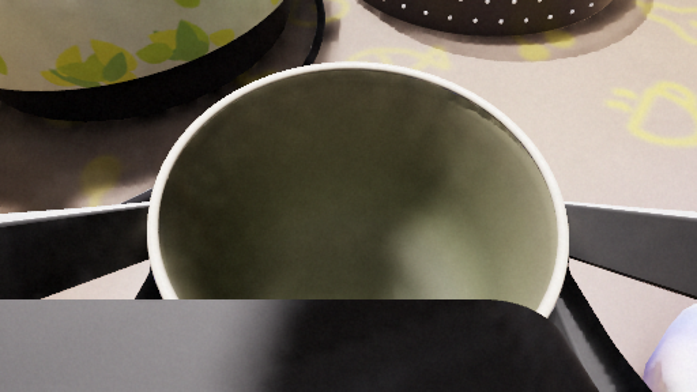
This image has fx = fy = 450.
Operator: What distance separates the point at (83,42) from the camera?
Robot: ~20.0 centimeters
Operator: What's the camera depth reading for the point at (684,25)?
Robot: ~31.1 centimeters
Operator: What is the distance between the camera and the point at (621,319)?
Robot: ~19.3 centimeters
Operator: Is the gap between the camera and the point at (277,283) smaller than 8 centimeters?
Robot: No
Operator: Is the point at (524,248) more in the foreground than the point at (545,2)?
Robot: Yes
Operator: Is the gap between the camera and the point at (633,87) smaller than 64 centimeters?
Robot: Yes
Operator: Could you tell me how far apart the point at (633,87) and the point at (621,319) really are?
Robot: ~15.6 centimeters
